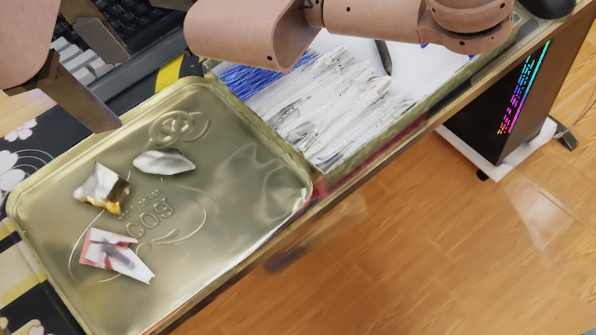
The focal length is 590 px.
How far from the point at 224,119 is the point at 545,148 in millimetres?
1083

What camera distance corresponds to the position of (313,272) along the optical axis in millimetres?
1340

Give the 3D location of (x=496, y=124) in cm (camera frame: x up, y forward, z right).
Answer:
(9.7, 131.1, 44.4)

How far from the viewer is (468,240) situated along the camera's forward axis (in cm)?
135.5

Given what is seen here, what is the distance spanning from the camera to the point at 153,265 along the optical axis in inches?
22.12

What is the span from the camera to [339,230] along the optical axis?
139.2 centimetres

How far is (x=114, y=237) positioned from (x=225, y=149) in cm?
14.6

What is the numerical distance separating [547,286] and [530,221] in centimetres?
16.0

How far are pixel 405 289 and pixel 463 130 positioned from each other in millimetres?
411

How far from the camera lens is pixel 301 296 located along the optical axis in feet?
4.299

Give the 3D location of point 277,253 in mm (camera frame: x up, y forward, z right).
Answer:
(-201, 1371, -47)

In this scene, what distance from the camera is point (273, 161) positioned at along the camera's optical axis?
2.025 ft

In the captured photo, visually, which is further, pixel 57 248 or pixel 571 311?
pixel 571 311

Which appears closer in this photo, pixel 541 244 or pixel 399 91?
pixel 399 91

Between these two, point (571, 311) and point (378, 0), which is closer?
point (378, 0)

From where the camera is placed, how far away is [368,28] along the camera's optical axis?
480mm

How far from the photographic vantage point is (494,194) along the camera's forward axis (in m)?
1.416
